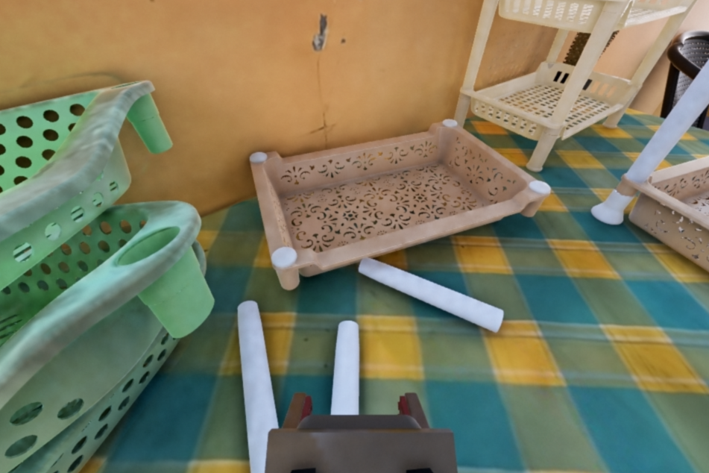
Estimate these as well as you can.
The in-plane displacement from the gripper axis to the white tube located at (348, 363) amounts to 0.4 centimetres left and 1.8 centimetres down.
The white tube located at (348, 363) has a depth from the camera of 19.9 centimetres.
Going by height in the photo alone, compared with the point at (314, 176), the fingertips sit lower.
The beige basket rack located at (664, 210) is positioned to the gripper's right.
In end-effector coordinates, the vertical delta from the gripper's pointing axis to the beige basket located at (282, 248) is 5.6 centimetres up.
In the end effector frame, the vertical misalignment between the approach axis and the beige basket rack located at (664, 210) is 8.3 centimetres up.
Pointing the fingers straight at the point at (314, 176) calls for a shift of 4.8 centimetres left and 12.4 centimetres up.
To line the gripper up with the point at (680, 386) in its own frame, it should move 22.8 centimetres right and 3.7 centimetres down.
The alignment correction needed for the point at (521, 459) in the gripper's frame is 10.0 centimetres right and 6.2 centimetres down.
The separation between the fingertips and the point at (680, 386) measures 24.4 centimetres.
